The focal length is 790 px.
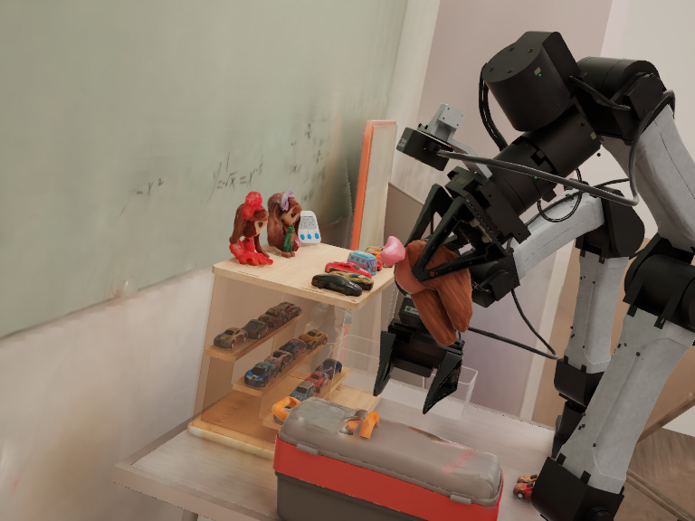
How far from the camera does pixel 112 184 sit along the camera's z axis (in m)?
1.09

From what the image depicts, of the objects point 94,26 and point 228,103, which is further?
point 228,103

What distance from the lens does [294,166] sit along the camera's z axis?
5.869 feet

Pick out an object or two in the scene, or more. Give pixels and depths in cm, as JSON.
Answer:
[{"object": "black toy car", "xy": [328, 281], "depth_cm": 106.3}]

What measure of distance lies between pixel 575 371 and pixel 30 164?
87.5 cm

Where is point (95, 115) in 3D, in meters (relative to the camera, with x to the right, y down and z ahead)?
(-0.322, -0.186, 1.011)

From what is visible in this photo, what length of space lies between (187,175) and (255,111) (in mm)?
266

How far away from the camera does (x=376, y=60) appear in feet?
7.35

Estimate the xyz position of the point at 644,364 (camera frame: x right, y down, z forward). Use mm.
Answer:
(315, 111, 839)

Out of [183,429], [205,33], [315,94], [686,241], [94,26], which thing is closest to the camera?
[686,241]

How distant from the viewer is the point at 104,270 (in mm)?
1119

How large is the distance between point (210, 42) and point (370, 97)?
3.480 ft

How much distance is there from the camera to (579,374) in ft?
4.19

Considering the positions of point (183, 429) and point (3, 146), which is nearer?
point (3, 146)

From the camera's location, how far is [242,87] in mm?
1418

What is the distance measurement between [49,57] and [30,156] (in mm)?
114

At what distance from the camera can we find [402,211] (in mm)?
2199

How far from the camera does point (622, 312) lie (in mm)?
2409
